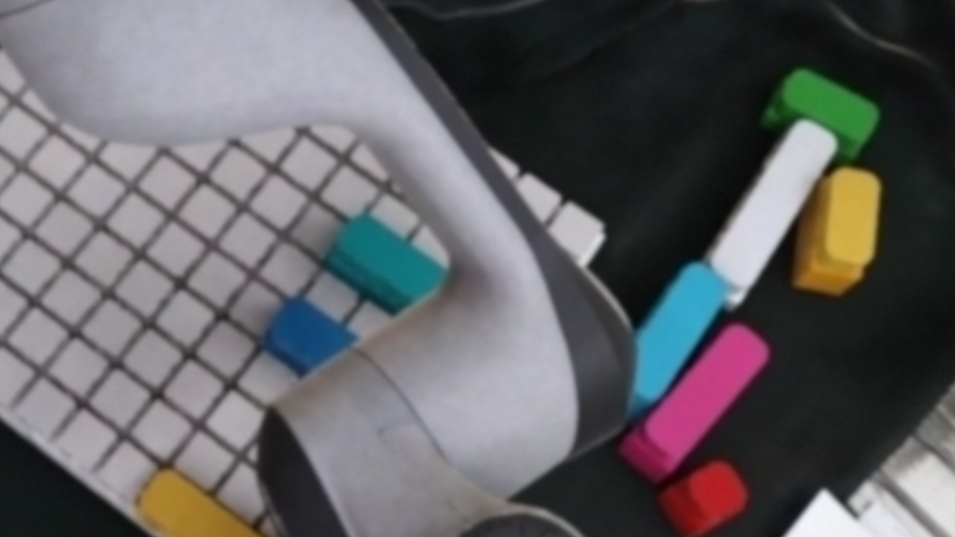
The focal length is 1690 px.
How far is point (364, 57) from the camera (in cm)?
68.6
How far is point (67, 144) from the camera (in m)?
1.072
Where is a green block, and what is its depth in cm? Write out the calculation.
Location: (829, 102)
Edge pixels: (774, 93), (865, 139)
Span in pixels = √((865 - 774)² + (139 - 93)²) = 102 px
Real span ≈ 6.6 cm
Distance = focal length · real span / span in pixels = 1690 · 6.6 / 102 = 109.4 cm
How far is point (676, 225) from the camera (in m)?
1.104
